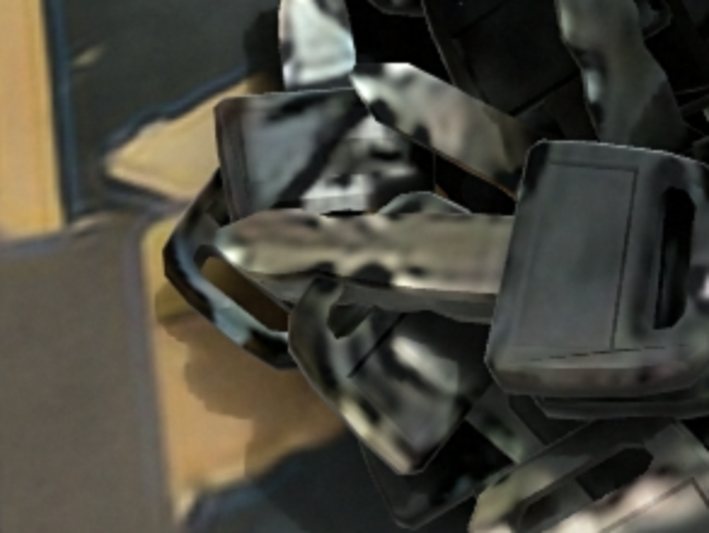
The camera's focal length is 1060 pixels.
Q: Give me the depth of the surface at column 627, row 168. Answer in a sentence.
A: I'd estimate 10.1 cm.
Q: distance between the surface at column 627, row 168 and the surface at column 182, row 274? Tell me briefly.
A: Around 5.5 cm, point to point.
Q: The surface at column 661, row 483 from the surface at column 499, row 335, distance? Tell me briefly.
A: Looks like 2.0 cm.
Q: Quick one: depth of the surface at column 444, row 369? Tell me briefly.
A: Around 10.9 cm.
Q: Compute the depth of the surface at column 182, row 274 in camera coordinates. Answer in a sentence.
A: It's about 12.8 cm away.
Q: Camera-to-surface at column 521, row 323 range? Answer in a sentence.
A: I'd estimate 9.7 cm.
